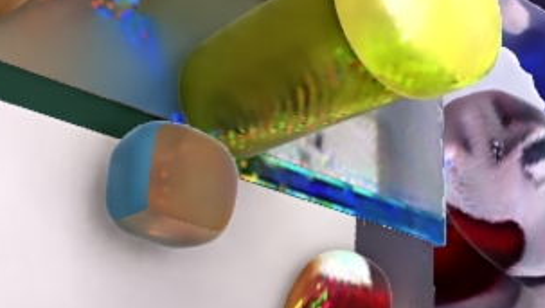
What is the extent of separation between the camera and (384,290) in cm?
41.8

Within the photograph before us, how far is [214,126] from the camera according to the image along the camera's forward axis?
1.151 ft

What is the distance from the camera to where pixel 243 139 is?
13.80 inches

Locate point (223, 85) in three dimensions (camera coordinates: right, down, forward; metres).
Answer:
(-0.023, -0.032, 0.335)

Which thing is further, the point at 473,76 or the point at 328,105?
the point at 328,105

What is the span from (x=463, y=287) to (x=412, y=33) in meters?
0.48

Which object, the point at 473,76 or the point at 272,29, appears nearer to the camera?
the point at 473,76

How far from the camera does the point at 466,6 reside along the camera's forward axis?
295 millimetres

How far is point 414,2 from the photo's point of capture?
273mm

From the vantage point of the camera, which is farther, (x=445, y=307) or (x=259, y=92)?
(x=445, y=307)

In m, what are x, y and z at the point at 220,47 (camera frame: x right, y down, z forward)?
(-0.025, -0.050, 0.340)

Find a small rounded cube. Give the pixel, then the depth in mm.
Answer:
(180, 182), 290 mm

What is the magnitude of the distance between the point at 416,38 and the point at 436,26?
0.048 ft

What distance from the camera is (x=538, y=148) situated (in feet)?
2.34

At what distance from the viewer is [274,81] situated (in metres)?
0.31

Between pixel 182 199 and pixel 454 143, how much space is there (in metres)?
0.44

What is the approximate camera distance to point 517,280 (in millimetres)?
725

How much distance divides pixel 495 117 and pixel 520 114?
35 millimetres
